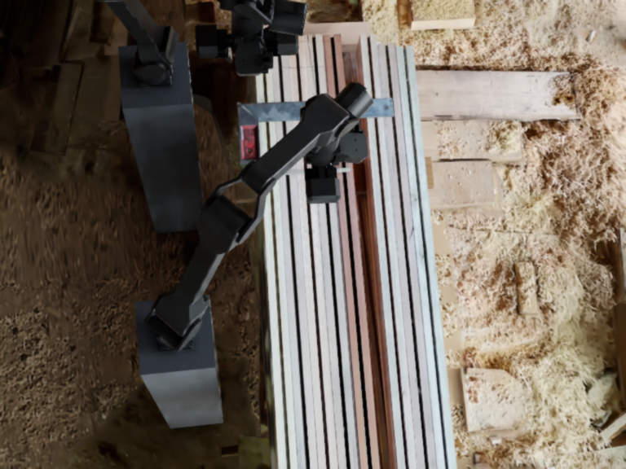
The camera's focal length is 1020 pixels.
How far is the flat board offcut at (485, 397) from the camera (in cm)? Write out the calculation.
Actual span ≈ 13.1 cm
Edges: (463, 400), (524, 393)
Apparent span = √((524 − 463)² + (400 − 393)²) = 61 px
Distance = focal length × actual span / apparent span = 1020 × 13.1 / 61 = 219.0 cm
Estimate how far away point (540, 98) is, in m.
2.314
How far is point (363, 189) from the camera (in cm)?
212.5
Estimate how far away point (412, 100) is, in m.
2.096
